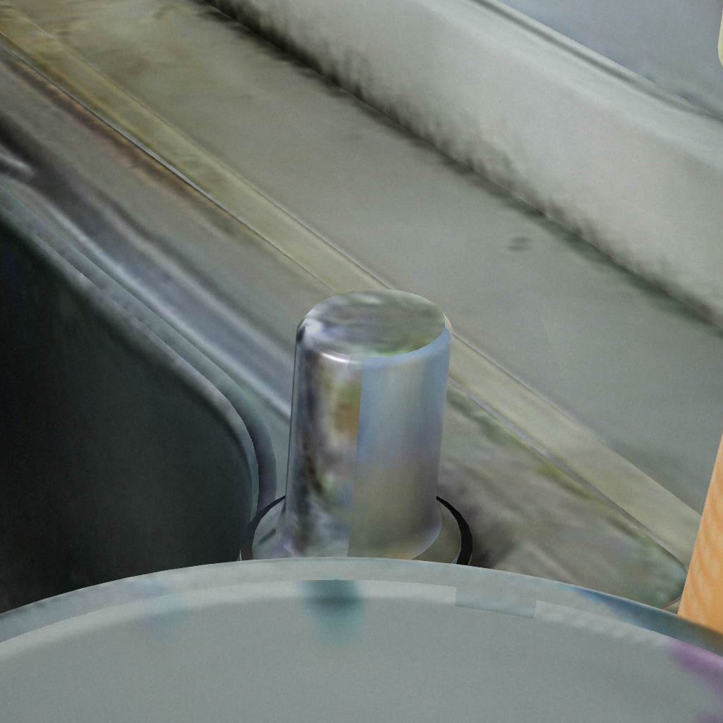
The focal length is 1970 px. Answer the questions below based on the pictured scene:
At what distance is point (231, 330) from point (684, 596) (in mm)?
194

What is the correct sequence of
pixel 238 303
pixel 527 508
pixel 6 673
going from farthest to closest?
pixel 238 303 > pixel 527 508 > pixel 6 673

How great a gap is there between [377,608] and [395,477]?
104mm

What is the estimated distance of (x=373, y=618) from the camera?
0.281 m

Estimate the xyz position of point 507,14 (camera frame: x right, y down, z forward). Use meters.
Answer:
(0.041, -0.097, 0.550)

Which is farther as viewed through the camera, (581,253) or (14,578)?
(14,578)

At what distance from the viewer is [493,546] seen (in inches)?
16.18

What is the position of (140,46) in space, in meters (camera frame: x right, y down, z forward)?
(-0.070, -0.100, 0.624)

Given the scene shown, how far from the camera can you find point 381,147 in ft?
1.864

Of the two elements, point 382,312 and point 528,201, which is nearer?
point 382,312

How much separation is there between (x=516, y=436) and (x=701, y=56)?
0.396 ft

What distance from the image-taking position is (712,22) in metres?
0.490

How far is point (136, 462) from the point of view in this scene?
51.0 centimetres

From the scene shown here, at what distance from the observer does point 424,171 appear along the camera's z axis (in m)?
0.556

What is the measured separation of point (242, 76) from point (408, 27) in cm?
6.7

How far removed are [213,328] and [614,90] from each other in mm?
122

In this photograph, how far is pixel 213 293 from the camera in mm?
493

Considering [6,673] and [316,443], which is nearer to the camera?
[6,673]

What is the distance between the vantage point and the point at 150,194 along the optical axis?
1.751 ft

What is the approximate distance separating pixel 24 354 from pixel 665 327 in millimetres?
181

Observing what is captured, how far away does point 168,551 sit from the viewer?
50.8cm

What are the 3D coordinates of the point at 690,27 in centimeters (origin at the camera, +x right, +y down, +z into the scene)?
(8.3, -8.4, 49.7)

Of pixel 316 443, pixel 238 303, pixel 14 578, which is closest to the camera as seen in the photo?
pixel 316 443
